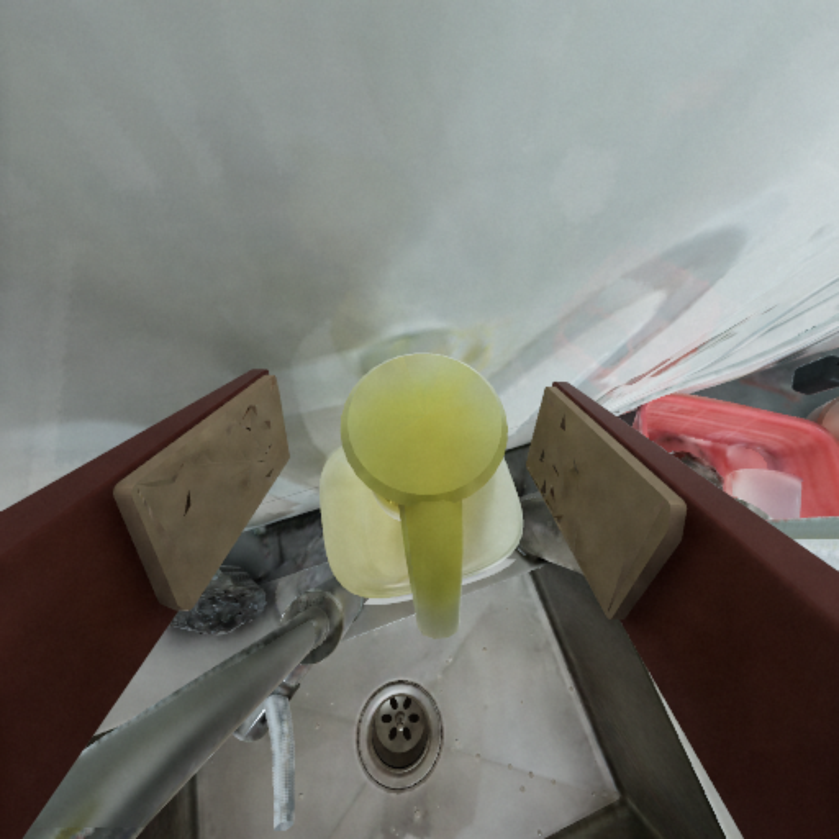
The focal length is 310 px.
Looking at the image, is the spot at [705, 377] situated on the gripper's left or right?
right

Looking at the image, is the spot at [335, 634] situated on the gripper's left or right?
left

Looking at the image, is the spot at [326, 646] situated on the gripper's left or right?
left

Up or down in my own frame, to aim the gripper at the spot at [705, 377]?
down

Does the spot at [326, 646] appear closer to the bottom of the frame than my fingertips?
yes

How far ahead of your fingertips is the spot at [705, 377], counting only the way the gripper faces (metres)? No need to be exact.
~0.19 metres

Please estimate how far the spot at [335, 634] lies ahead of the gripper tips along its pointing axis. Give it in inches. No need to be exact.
~2 inches

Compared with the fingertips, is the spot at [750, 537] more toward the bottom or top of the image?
bottom

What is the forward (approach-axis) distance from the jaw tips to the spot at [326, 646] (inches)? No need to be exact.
~2 inches

